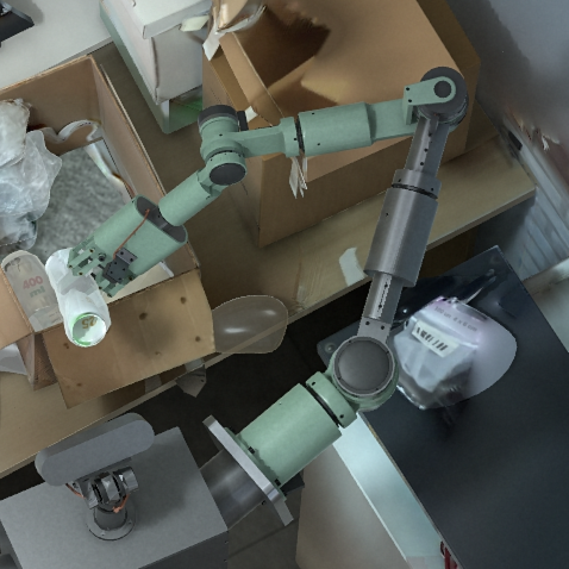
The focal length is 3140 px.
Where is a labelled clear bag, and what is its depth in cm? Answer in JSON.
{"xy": [479, 352], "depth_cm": 473.6}
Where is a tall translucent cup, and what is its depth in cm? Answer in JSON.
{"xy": [77, 292], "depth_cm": 447.0}
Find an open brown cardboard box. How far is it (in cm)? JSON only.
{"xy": [143, 343], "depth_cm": 470.1}
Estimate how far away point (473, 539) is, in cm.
463.9
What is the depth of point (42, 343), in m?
4.725
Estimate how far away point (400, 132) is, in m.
4.362
